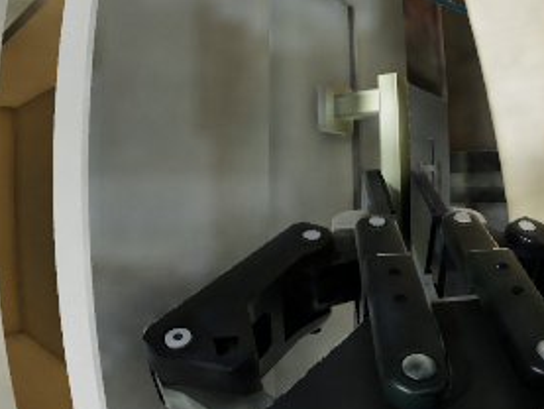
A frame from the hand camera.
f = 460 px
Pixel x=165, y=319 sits 9.2 cm from the camera.
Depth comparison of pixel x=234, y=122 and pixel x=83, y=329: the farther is pixel x=234, y=122.
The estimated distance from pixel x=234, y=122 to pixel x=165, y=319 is 6.5 cm.
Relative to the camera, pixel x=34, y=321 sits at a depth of 50.4 cm.
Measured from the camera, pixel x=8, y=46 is 30.2 cm away.
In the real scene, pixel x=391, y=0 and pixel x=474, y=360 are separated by 19.4 cm, point to point.
